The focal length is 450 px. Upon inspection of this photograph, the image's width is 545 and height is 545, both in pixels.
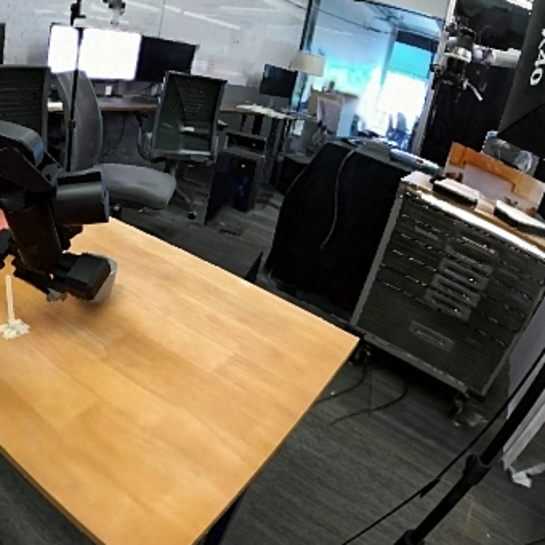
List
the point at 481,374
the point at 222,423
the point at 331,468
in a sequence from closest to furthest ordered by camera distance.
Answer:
the point at 222,423 → the point at 331,468 → the point at 481,374

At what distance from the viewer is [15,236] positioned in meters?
0.479

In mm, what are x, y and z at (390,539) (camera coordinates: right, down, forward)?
(427, 853, 1261)

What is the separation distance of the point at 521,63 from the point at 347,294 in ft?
6.031

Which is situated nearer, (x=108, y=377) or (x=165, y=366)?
(x=108, y=377)

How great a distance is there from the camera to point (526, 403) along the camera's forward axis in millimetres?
516

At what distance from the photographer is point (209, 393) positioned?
23.49 inches

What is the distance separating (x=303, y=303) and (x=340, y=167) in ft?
2.582

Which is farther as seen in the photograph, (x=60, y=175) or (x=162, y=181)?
(x=162, y=181)

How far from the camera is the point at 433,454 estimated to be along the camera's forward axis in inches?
66.30

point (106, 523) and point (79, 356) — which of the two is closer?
point (106, 523)

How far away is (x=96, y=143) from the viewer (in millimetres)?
2215

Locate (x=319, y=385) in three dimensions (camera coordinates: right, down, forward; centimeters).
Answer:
(7.7, 17.3, 68.0)

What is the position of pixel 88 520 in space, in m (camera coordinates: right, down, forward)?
(-0.178, 0.249, 0.372)

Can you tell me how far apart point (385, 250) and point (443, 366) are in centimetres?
56.7

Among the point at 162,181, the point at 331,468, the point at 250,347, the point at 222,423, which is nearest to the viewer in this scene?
the point at 222,423

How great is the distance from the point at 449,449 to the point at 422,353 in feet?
1.438

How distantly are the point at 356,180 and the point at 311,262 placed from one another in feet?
1.681

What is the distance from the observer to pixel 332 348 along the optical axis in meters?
0.783

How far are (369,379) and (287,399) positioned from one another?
1.509 meters

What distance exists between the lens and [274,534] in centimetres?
118.2

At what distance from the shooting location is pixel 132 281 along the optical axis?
807 mm

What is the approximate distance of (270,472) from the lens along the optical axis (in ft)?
4.594
